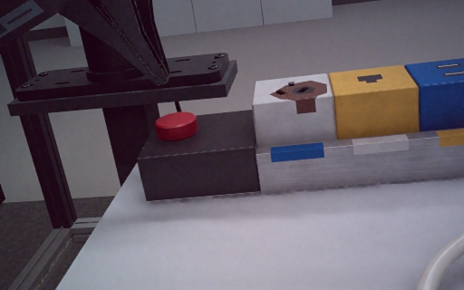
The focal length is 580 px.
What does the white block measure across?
Around 4.6 cm.

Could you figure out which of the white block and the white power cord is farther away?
The white block.

